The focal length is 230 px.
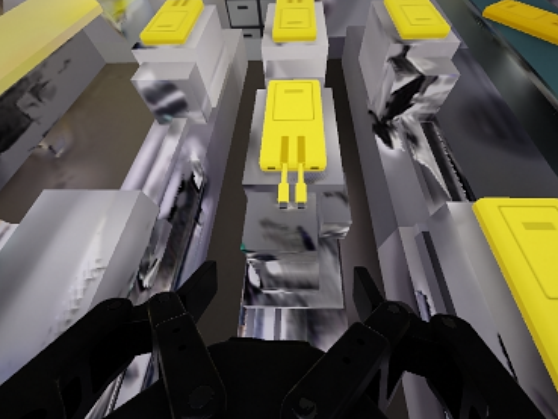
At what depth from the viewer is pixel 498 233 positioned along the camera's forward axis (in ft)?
0.587

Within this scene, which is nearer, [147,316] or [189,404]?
[189,404]

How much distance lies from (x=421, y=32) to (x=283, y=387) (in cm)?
44.5

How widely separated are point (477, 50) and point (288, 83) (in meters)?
0.428

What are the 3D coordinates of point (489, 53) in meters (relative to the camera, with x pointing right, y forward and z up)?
(0.389, 0.374, 0.292)

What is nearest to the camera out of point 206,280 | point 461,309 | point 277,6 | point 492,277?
point 206,280

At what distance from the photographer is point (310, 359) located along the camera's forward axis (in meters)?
0.081

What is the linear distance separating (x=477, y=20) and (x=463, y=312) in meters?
0.559

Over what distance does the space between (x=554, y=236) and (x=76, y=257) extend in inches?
15.41

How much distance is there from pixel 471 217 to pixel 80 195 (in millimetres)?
378

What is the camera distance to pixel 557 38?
32.6 centimetres

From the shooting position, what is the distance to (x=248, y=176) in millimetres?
241

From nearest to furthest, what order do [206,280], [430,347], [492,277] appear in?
[430,347], [206,280], [492,277]

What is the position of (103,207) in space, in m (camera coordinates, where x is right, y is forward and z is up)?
(-0.171, 0.236, 0.006)

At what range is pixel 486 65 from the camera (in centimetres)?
38.3

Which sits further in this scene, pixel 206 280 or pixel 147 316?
pixel 206 280

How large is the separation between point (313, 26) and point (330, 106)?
15.1 centimetres

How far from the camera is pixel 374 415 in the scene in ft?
0.212

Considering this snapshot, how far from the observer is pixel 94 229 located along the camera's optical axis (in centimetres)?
22.6

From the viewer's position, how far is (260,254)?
0.210 meters

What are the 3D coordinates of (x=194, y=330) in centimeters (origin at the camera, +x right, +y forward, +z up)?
(-2.8, 8.5, -3.9)

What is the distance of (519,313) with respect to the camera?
0.169 m

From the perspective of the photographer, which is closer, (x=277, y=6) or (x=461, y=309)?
(x=461, y=309)
